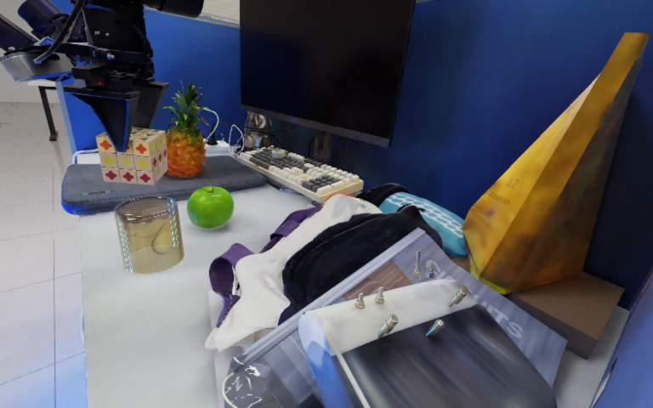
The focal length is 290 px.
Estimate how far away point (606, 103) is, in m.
0.269
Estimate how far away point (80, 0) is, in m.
0.261
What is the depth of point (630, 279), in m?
0.413
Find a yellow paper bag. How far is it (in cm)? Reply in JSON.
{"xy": [530, 214], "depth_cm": 32.7}
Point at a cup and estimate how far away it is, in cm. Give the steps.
Position in the image: (161, 246)
Endpoints: (144, 195), (155, 273)
Size in the image = √((155 - 144)² + (273 - 195)²) = 79 px
True size ≈ 11.4 cm
Distance = focal length · true size / size in the image = 290 · 11.4 / 79 = 41.8 cm
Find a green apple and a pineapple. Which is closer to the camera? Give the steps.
Green apple: at (209, 210), depth ≈ 50.0 cm
Pineapple: at (183, 138), depth ≈ 68.2 cm
Depths: 50.0 < 68.2
Closer to the camera: green apple
